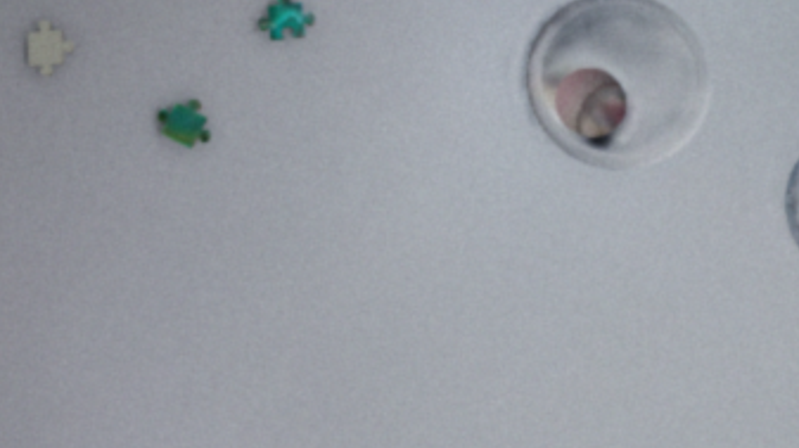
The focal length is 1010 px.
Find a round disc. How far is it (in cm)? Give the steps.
Position in the image: (610, 96)
Edges: (526, 80), (710, 80)
Apparent span = 710 − 526 = 184 px
Physical span ≈ 6.7 cm
Distance = focal length × physical span ÷ apparent span = 1010 × 6.7 ÷ 184 = 36.8 cm
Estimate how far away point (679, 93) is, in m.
0.372
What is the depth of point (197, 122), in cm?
38.0
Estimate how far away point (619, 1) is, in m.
0.378
